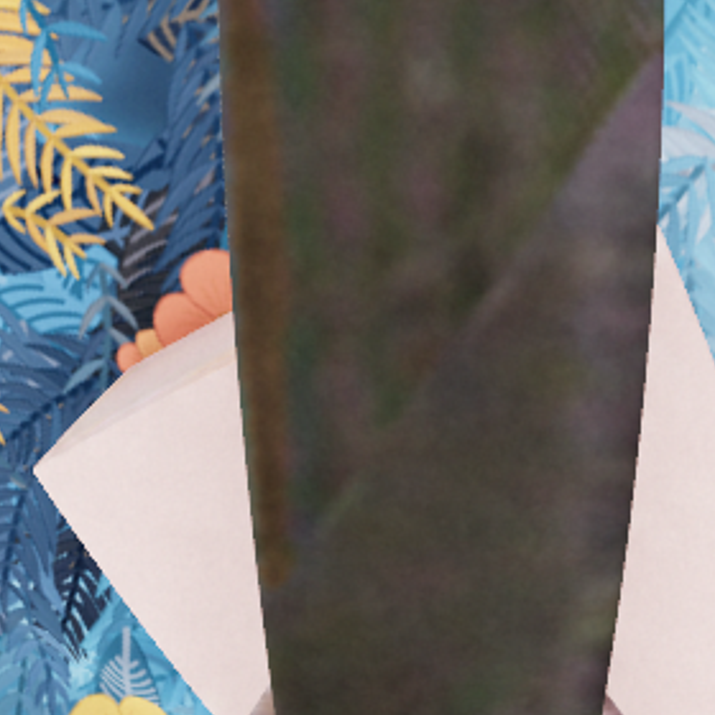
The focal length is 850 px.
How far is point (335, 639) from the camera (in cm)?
11.1
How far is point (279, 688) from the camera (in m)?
0.114
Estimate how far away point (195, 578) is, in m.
0.186
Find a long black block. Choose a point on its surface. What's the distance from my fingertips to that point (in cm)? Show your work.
Where the fingertips would meet: at (433, 704), depth ≈ 15.2 cm
Long black block: at (460, 60), depth ≈ 8.6 cm
Ahead = object depth - fingertip depth = 8.6 - 15.2 = -6.6 cm
Right of the fingertips ≈ 0.1 cm
Down from the fingertips ≈ -9.5 cm
Distance = √(ahead² + right² + down²) = √((-6.6)² + 0.1² + (-9.5)²) = 11.6 cm
